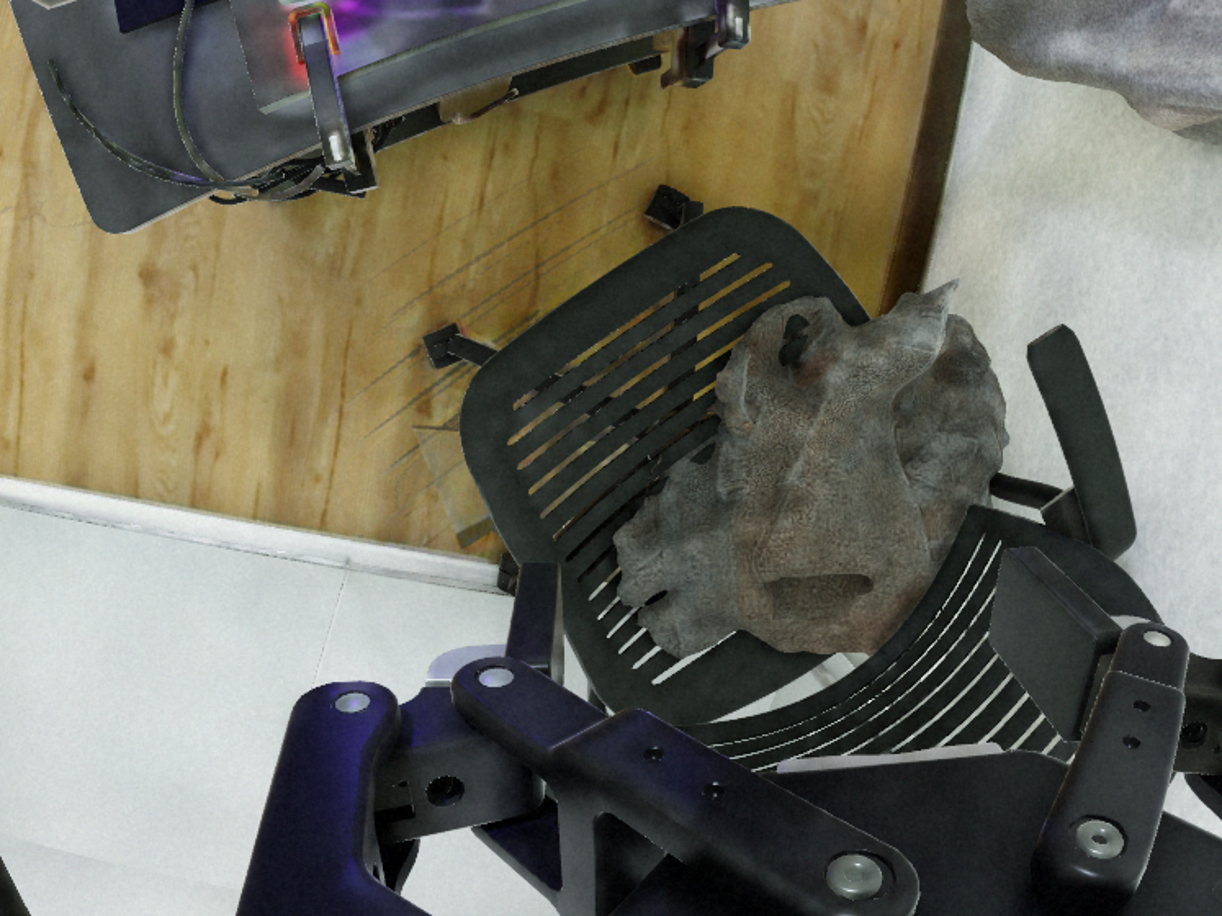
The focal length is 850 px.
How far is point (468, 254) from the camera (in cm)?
118.6
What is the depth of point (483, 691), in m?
0.11
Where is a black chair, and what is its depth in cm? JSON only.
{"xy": [736, 674], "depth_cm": 90.3}
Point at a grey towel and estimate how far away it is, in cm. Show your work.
Position in the image: (669, 522)
Edges: (654, 642), (806, 296)
Size in the image = √((806 − 654)² + (642 − 296)²) = 378 px
Actual size ≈ 37.9 cm
Distance from the camera = focal length × actual size / size in the image = 850 × 37.9 / 378 = 85.2 cm
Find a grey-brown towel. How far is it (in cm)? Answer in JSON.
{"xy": [841, 552], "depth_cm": 76.2}
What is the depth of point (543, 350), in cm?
77.3
